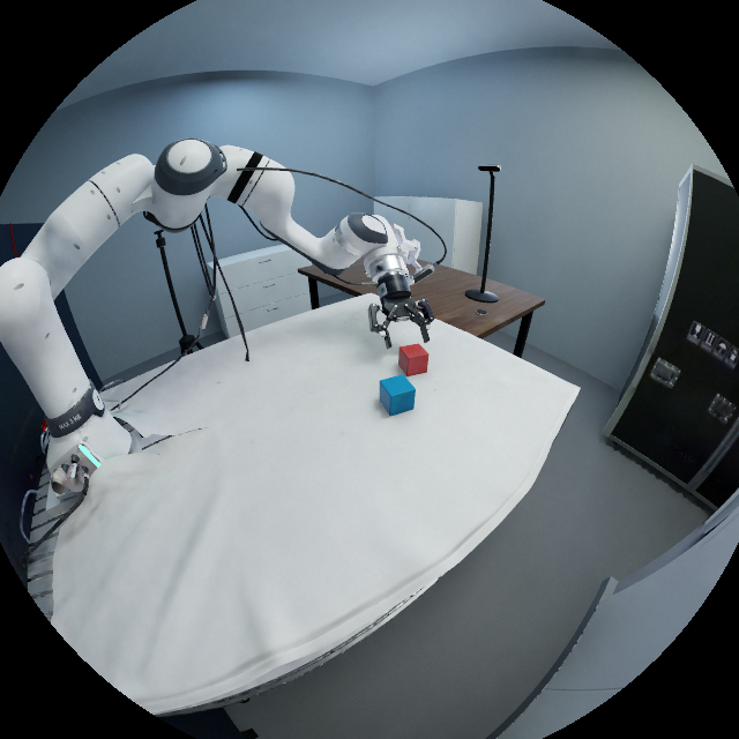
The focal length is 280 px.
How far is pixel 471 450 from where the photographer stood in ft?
1.400

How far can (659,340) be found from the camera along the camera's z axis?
0.834 metres

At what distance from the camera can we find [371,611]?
0.228 metres

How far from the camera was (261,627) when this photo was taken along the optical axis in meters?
0.198

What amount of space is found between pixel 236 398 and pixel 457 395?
460 mm

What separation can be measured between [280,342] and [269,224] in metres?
0.336

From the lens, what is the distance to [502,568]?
81.0 cm

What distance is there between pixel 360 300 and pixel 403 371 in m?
0.469

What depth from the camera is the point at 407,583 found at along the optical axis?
254mm

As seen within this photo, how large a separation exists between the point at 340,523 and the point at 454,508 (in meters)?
0.156

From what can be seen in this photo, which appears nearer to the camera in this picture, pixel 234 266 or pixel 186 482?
pixel 186 482

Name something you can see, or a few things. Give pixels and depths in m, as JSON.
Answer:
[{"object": "red cube", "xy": [411, 366], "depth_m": 0.588}, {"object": "blue cube", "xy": [397, 402], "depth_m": 0.487}]

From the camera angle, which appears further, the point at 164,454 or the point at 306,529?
the point at 164,454

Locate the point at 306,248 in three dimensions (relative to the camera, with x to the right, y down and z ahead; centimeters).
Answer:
(-14.4, -27.7, 59.3)

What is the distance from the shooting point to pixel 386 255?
0.609 m

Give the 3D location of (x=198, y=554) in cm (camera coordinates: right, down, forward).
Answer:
(-22.3, 24.1, 26.2)

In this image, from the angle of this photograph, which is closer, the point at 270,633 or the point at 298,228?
the point at 270,633

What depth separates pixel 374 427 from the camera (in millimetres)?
480
